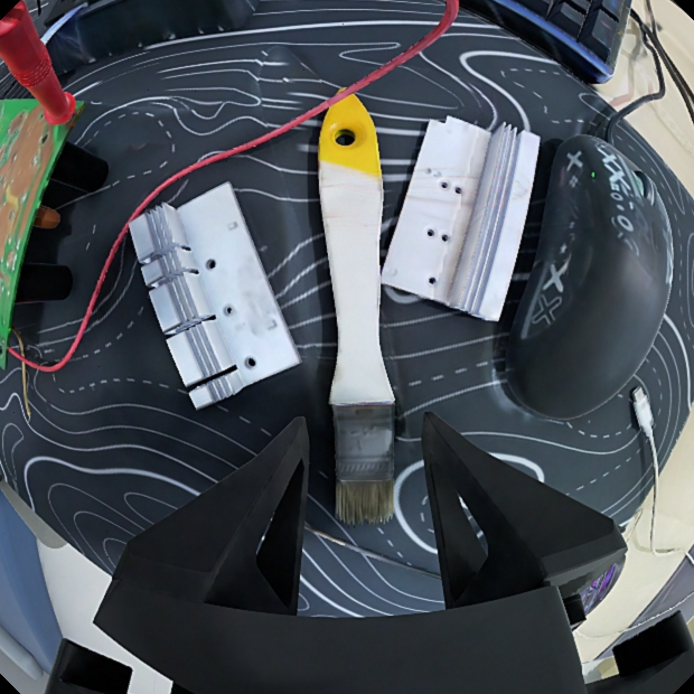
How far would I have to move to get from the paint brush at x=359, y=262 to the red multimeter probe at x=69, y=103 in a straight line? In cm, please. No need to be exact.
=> 12cm
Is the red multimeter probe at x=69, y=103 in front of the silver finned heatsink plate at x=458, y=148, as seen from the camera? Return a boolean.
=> true
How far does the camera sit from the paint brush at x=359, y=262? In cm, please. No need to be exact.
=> 11cm
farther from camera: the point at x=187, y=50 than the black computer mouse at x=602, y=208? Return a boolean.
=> true
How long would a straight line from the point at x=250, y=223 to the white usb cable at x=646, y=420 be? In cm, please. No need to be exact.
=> 21cm
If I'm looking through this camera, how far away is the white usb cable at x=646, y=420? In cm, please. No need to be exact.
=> 12cm
